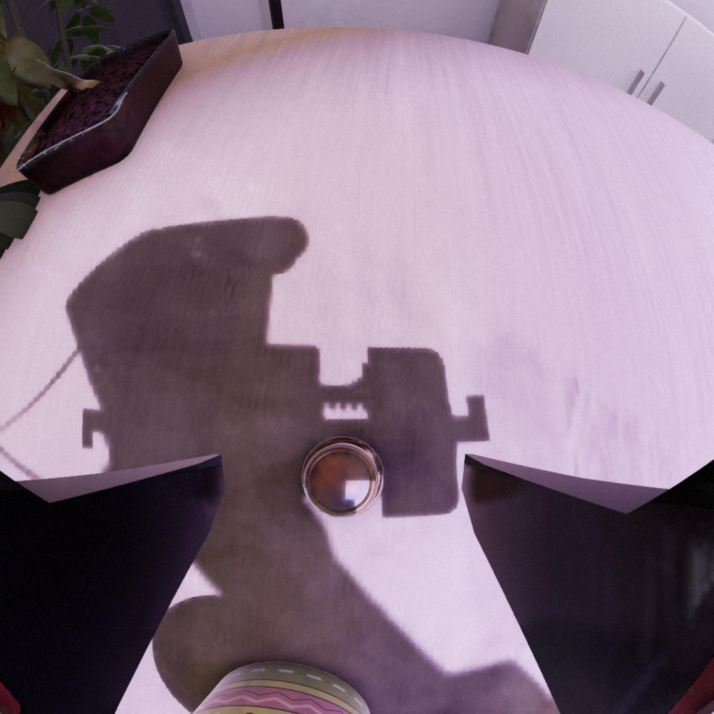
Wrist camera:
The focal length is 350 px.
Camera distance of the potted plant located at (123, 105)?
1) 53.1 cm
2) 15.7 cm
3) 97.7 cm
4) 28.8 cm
2
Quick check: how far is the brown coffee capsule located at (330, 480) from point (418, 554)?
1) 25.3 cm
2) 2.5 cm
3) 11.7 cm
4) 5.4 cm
4
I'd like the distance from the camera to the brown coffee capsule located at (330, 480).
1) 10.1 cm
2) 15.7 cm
1
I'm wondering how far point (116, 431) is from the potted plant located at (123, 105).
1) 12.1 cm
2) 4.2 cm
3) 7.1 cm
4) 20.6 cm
4
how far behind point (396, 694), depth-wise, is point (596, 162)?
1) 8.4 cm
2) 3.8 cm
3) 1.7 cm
1
